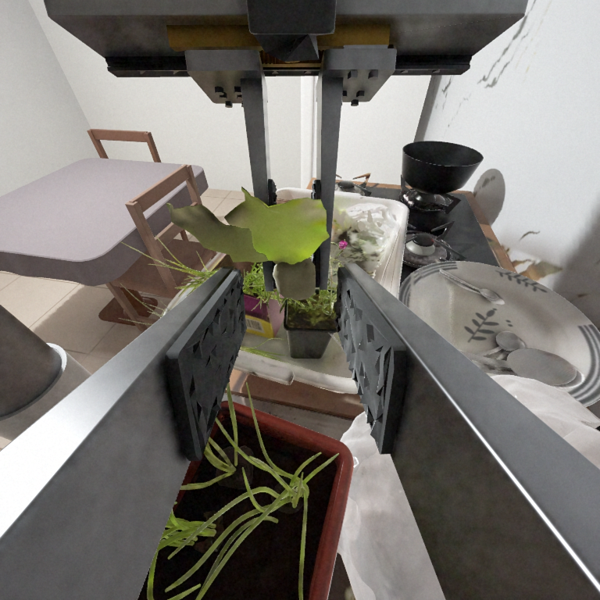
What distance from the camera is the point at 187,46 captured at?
9.6 centimetres

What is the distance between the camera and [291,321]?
1.010 feet

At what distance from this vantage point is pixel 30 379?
445mm

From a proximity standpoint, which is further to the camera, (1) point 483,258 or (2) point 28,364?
(1) point 483,258

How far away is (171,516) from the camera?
0.153 meters

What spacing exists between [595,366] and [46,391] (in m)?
0.822

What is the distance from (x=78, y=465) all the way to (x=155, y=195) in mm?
1237

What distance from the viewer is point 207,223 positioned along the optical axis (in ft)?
0.291

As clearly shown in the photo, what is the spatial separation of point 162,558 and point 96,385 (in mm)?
259

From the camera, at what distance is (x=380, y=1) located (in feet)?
0.295

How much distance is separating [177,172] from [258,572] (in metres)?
1.305

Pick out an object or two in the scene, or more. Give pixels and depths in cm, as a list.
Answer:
- lettuce seedling (305, 226): 9.5 cm
- wooden furniture (148, 136): 154.2 cm
- green chive seedling (289, 501): 20.4 cm
- black cooking pot (440, 177): 65.1 cm

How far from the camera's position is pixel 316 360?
0.357 meters

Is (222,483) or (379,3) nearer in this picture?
(379,3)

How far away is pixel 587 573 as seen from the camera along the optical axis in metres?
0.016

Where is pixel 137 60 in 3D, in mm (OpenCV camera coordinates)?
(-71, -105, 116)

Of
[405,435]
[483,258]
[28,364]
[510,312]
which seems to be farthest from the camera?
[483,258]

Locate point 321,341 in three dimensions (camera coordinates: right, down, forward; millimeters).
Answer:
(26, 50, 319)
